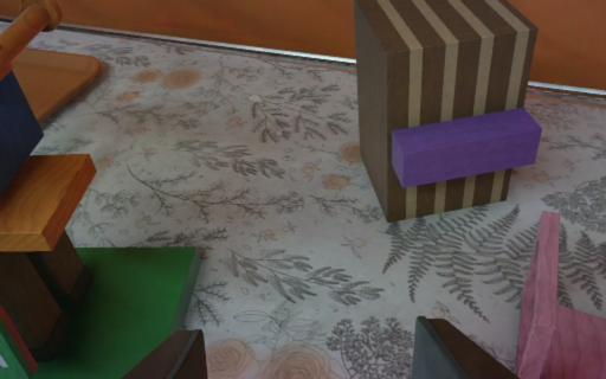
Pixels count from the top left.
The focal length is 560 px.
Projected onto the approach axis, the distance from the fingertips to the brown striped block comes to 24 cm.
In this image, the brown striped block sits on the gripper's right.
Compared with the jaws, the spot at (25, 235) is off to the left.
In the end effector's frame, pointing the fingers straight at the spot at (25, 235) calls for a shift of 12 cm left and 6 cm down.
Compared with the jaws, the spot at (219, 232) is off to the left.
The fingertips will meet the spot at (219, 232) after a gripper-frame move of 6 cm left, 14 cm down and 26 cm forward.
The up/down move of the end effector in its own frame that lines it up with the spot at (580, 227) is 12 cm down.
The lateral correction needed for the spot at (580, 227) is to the right.
